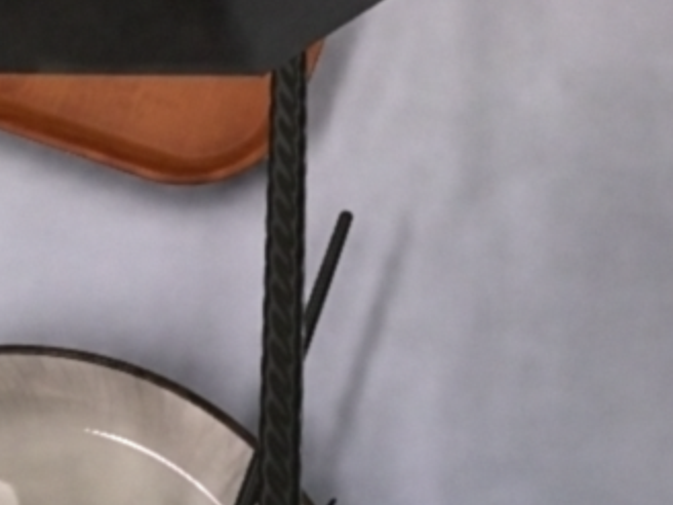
- Can you tell how far the spot at 516,29 is from the camera, in centimeters? Just the number.
= 19.1
- Camera distance of the spot at 454,54, in centimeters? Just the number.
= 19.1
- Is it more than 40 centimetres from the camera to the spot at 436,35?
= no
- Could you check if the spot at 21,389 is closer to the camera than 8 centimetres?
= no
- how far apart the spot at 600,122 and the spot at 454,54
[centimeters] Just the number.
= 5.1
- Work out how far the spot at 306,411 is from the camera's viewpoint. [centimeters] Just the number.
= 18.6
- Let me know the depth of the spot at 600,122. [centimeters] Just the number.
= 18.7
- Tell me how far it is between the spot at 306,411 and the spot at 436,35. [centimeters] Just the number.
= 12.2
